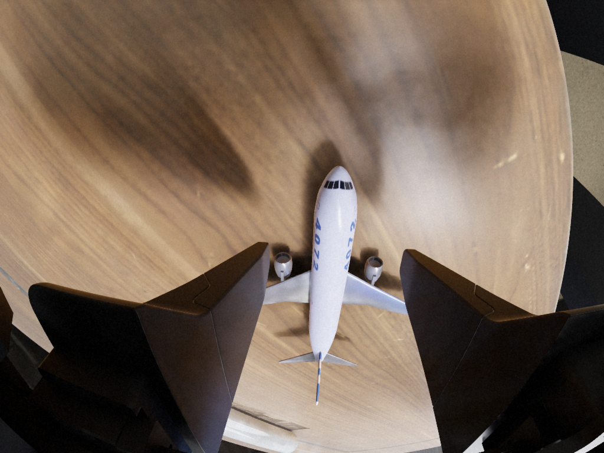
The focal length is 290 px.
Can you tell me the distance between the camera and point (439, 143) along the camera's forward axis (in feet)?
0.346

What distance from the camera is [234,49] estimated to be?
0.088 metres

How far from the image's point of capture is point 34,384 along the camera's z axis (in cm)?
32.8

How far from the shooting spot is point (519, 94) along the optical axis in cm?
8.6

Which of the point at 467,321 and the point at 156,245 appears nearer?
the point at 467,321

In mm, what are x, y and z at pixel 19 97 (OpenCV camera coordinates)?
(-151, -69, 93)

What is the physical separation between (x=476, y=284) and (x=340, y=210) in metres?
0.117

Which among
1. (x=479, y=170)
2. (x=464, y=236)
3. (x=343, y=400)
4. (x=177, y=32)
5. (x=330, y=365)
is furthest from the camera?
(x=343, y=400)

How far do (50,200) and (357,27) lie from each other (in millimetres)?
193

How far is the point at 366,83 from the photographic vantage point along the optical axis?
0.094 meters

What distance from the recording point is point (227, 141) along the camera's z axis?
11.2 cm

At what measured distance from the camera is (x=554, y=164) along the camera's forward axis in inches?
4.03

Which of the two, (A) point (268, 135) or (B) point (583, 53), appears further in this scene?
(B) point (583, 53)

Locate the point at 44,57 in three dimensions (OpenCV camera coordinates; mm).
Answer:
(-121, -79, 83)

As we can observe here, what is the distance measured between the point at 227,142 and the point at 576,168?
1578 mm

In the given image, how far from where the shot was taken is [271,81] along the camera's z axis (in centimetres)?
9.6

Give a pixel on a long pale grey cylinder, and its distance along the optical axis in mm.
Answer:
(259, 427), 366 mm

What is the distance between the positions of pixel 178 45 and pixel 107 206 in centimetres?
9.8
